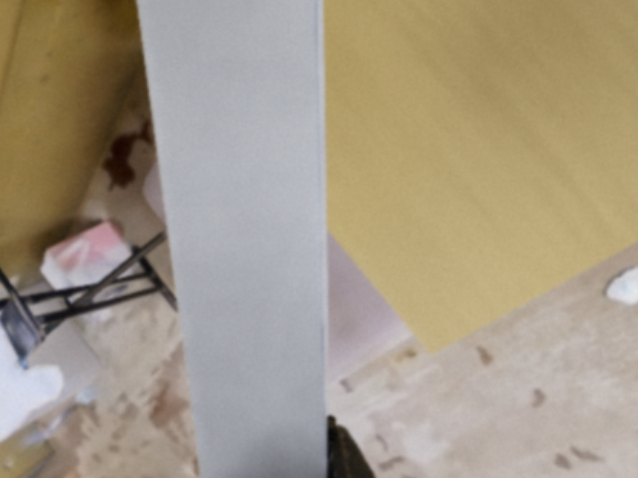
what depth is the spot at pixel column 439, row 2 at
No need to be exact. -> Maybe 38 cm.
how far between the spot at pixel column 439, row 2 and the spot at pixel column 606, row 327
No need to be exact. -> 103 cm
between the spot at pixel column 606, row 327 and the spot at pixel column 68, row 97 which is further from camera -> I'd go with the spot at pixel column 68, row 97.
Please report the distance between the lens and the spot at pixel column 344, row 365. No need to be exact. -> 109 cm, roughly.
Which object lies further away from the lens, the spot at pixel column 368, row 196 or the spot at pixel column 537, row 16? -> The spot at pixel column 368, row 196 sits farther back.
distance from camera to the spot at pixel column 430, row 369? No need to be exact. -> It's roughly 151 cm from the lens.
